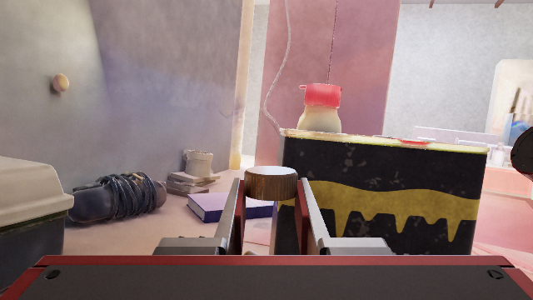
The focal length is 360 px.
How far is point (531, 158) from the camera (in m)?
0.371
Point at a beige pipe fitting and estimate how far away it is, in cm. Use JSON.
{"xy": [194, 164], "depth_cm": 107.0}
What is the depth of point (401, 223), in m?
0.282
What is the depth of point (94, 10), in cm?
72.6
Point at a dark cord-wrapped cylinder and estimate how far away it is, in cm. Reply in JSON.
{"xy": [97, 205], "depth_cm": 69.3}
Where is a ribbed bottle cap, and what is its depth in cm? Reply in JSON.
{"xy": [272, 190], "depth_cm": 18.5}
